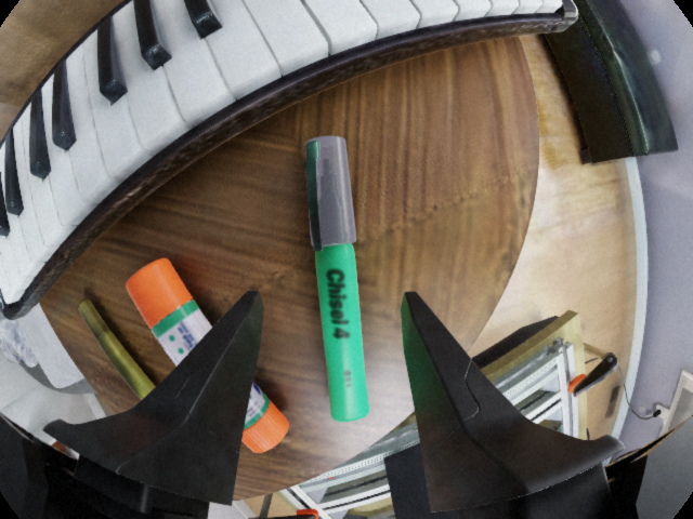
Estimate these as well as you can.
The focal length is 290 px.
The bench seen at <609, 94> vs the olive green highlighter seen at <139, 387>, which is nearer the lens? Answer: the olive green highlighter
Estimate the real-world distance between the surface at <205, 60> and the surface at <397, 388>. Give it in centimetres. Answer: 16.9 cm
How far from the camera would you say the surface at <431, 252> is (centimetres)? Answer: 12.8 cm
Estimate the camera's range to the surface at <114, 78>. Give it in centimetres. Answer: 6.7 cm
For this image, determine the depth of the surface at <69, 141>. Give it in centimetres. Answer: 7.4 cm
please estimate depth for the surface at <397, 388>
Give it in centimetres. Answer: 13.7 cm
